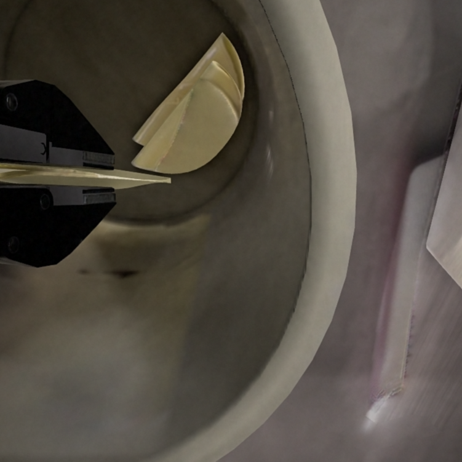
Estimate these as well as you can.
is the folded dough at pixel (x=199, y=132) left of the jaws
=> no
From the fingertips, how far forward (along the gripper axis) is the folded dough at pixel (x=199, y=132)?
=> I'd say 12.1 centimeters.
